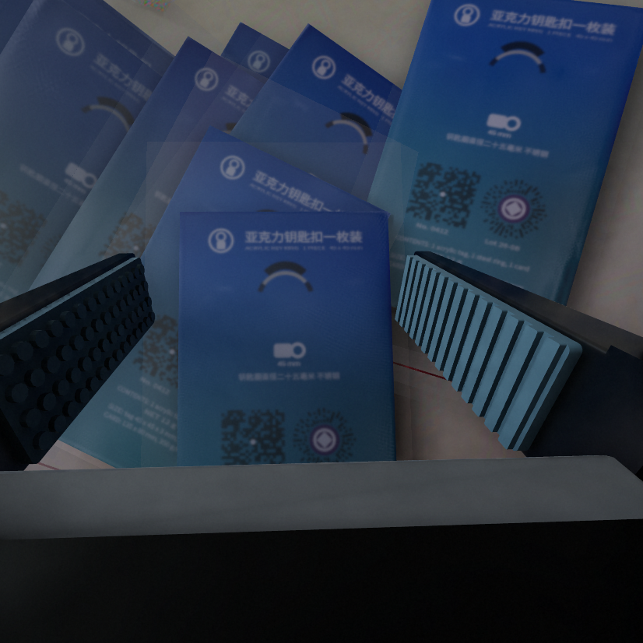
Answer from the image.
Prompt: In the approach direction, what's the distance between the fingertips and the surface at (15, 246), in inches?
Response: 0.8 inches along the approach axis.

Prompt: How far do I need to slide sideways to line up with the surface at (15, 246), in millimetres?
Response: I'd say 104 millimetres left.

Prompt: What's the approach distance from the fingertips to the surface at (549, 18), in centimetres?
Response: Around 5.5 centimetres forward.

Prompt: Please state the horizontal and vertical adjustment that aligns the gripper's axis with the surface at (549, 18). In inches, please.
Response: Shift 4.3 inches right and 3.4 inches up.

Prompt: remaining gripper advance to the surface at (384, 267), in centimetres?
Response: 0.6 centimetres in the pointing direction.

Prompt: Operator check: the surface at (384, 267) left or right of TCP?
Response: Pretty sure it's right.

